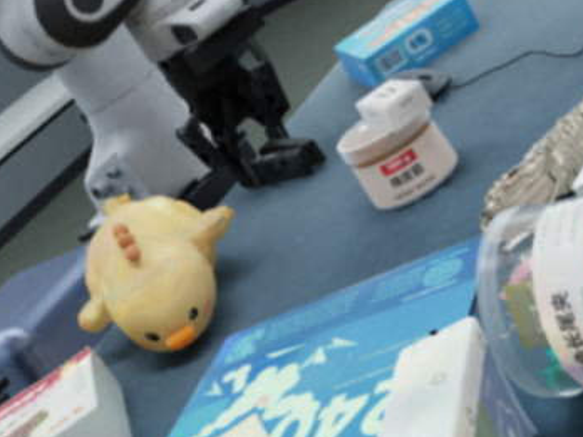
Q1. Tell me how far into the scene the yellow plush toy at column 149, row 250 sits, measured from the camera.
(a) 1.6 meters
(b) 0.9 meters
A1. b

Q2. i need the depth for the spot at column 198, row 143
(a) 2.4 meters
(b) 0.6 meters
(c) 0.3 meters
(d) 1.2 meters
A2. d

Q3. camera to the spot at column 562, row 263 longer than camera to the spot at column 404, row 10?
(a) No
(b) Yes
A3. a

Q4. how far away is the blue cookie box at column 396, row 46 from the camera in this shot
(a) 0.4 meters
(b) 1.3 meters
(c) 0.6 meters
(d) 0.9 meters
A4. b

